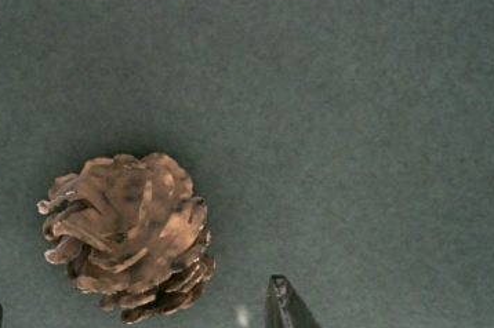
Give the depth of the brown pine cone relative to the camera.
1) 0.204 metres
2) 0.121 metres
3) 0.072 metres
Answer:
2
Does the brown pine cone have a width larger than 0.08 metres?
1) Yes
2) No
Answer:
2
